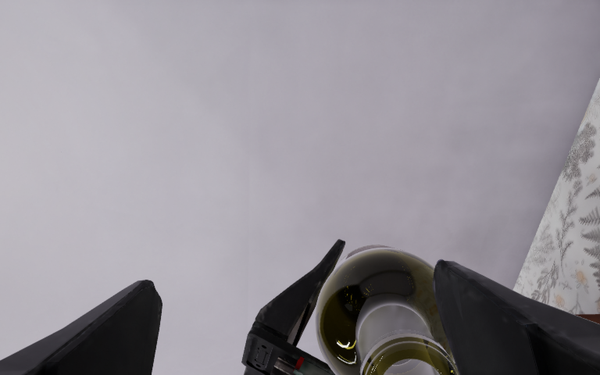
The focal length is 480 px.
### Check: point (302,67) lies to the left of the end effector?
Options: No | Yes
No

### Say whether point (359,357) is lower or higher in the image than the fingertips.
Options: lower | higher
lower

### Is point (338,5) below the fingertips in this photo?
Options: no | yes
no

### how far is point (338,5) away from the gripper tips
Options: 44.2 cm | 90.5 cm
44.2 cm

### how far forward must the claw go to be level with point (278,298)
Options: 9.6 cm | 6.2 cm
6.2 cm

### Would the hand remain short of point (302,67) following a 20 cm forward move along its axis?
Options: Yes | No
Yes

